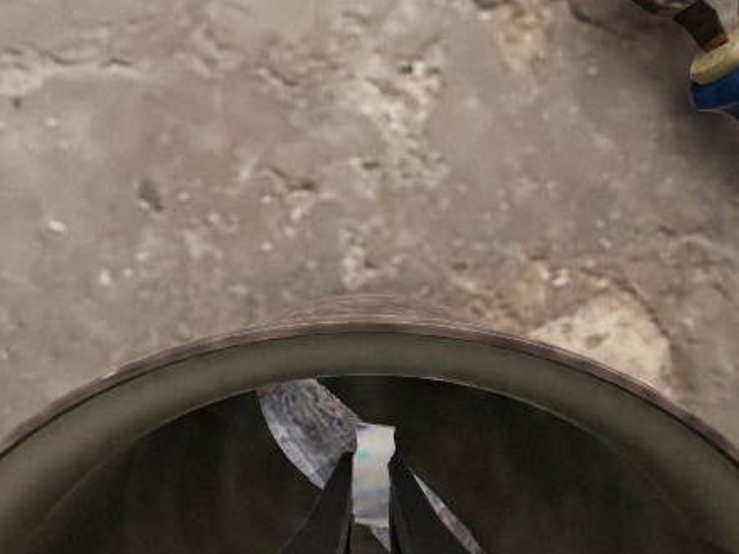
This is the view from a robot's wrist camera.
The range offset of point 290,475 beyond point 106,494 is 0.04m.
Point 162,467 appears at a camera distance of 0.12m.
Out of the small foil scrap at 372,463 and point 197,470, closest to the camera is the small foil scrap at 372,463.
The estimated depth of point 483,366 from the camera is 0.05m.
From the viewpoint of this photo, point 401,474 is 0.09m away.
